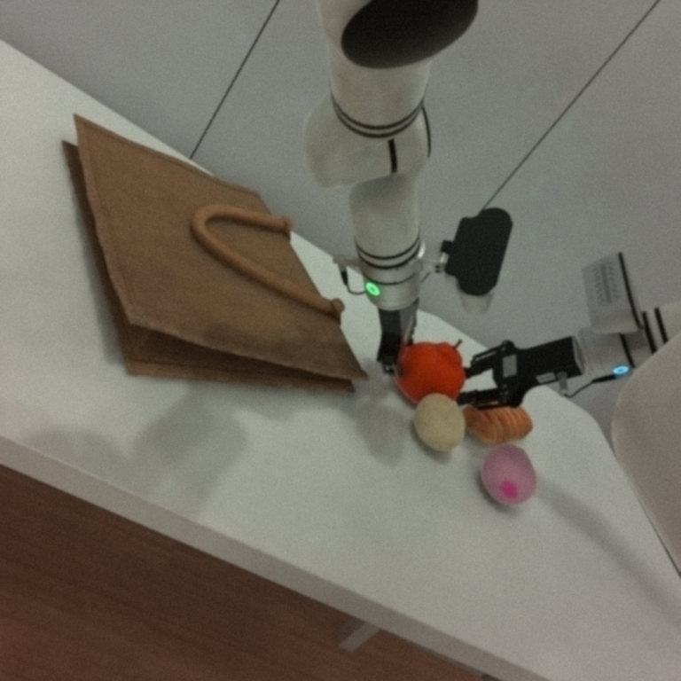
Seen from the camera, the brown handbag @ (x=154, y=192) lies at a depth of 68.9 cm.
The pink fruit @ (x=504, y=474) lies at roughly 67.5 cm from the camera.
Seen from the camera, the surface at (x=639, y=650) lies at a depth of 65.0 cm.
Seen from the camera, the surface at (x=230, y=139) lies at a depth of 88.5 cm.
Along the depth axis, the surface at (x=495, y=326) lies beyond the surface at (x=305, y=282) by 30.7 cm.
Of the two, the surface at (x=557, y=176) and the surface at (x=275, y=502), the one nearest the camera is the surface at (x=275, y=502).
